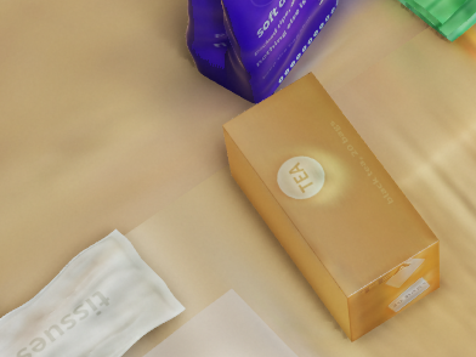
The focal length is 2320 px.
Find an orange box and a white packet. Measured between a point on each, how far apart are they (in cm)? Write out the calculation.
Orange box: pixel (334, 221), depth: about 147.1 cm
White packet: pixel (125, 293), depth: about 151.3 cm
Difference in the image plane: about 14.6 cm
Depth difference = 151.3 - 147.1 = 4.2 cm
Distance = sqrt(difference in the image plane^2 + depth difference^2) = sqrt(14.6^2 + 4.2^2) = 15.2 cm
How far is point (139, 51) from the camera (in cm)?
162.2
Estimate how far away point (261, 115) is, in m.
1.510
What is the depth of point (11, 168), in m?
1.579
